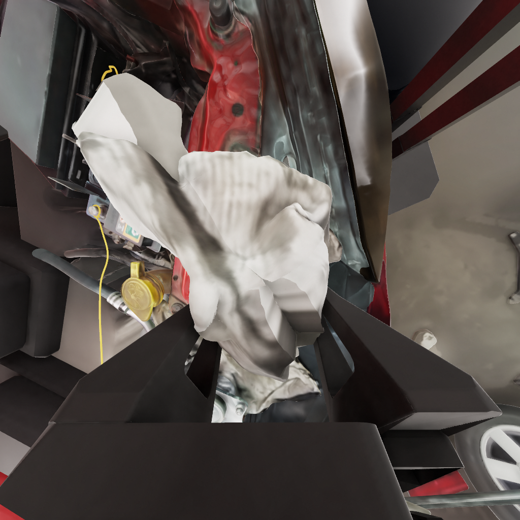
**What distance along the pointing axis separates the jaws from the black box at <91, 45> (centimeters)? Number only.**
31.1

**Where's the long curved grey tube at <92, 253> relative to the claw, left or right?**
left

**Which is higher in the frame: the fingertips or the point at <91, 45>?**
the point at <91, 45>

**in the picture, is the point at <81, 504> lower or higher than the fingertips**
lower

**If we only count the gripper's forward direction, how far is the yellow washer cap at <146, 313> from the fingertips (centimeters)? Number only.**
6.9

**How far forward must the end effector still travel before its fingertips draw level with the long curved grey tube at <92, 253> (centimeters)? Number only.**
20.0

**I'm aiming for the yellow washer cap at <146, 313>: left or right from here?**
left

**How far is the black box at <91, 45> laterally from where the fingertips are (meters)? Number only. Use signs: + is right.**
-0.257

